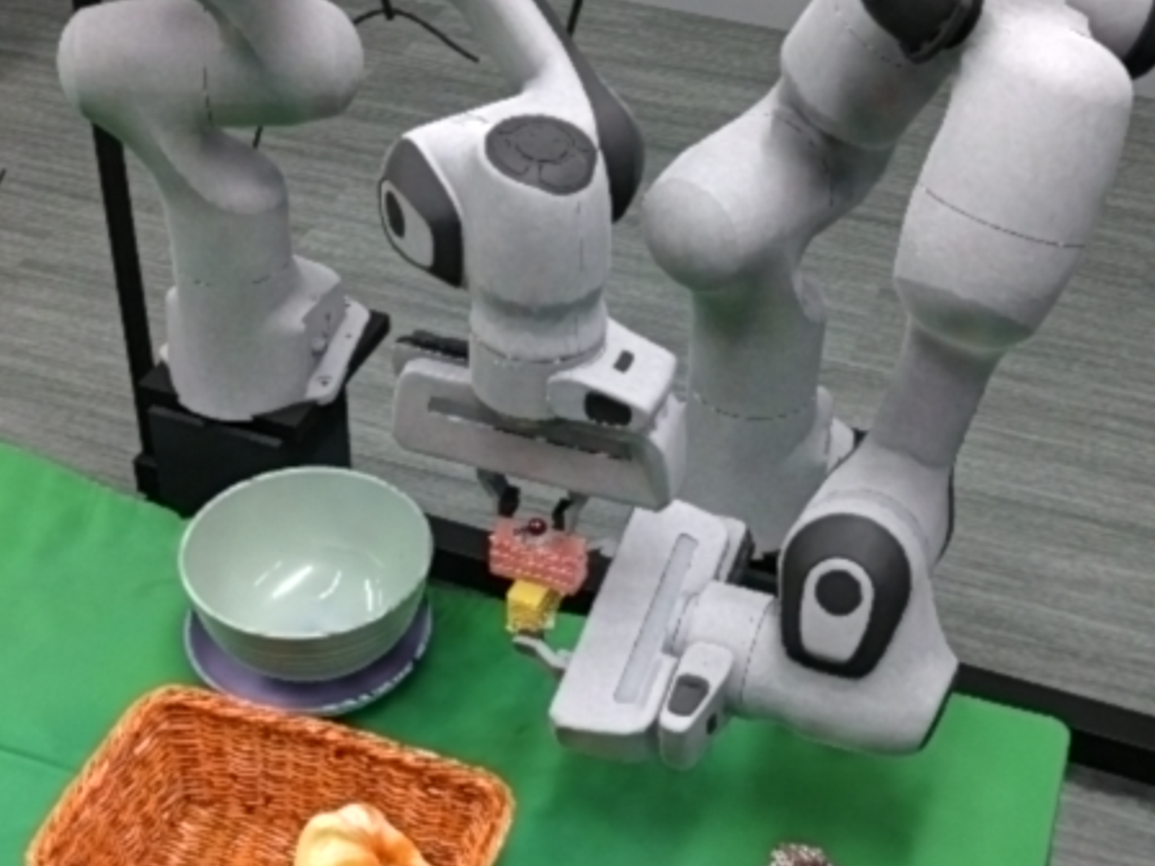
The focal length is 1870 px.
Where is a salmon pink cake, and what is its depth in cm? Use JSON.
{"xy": [550, 552], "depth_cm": 129.9}
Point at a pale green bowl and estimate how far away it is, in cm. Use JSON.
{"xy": [308, 563], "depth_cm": 157.3}
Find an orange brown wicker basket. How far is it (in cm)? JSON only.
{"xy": [220, 789], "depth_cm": 138.6}
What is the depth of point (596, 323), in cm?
117.1
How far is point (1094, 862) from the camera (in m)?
2.26
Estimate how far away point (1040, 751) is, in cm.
145.7
